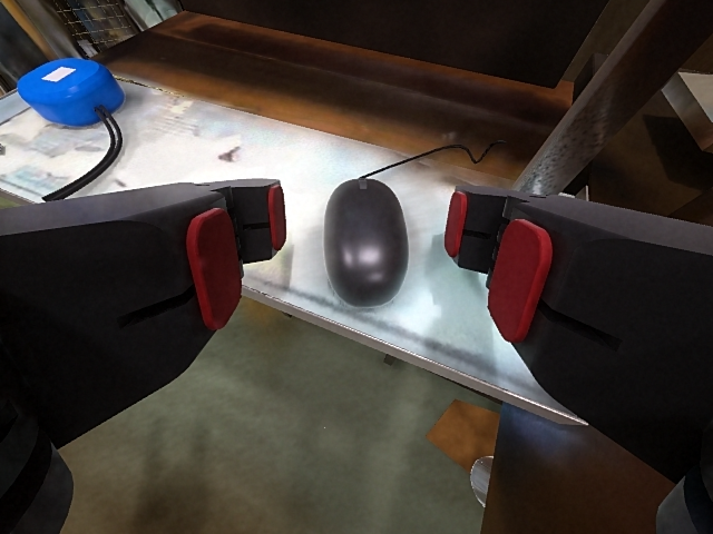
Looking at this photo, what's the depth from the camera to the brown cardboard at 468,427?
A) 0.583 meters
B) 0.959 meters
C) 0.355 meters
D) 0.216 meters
B
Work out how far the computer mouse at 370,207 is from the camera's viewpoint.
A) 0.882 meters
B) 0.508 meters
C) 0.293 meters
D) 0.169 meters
D
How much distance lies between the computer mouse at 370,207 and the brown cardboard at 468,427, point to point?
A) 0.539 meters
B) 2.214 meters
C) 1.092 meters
C
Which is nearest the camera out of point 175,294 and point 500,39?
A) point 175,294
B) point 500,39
A
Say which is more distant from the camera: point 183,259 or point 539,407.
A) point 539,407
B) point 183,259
A
